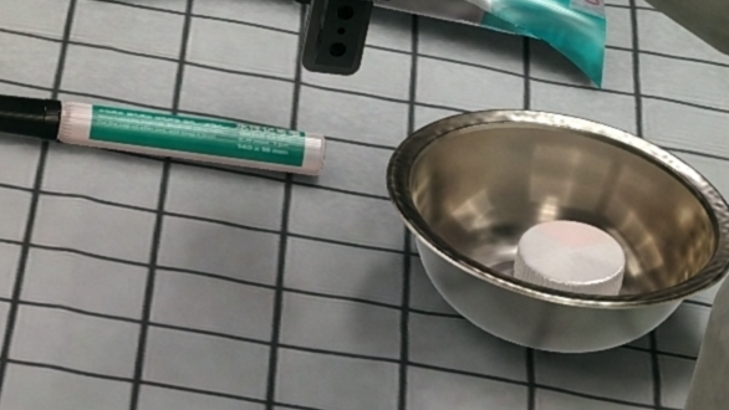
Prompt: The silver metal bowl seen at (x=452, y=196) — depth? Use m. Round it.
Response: ~1.5 m

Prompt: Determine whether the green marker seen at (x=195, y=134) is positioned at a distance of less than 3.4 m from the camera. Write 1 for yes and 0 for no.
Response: 1

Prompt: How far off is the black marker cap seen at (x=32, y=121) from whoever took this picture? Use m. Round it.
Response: ~1.5 m

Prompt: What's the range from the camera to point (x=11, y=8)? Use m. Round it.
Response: ~1.5 m

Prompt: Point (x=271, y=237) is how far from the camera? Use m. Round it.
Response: ~1.4 m

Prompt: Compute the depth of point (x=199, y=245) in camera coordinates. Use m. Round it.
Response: ~1.4 m

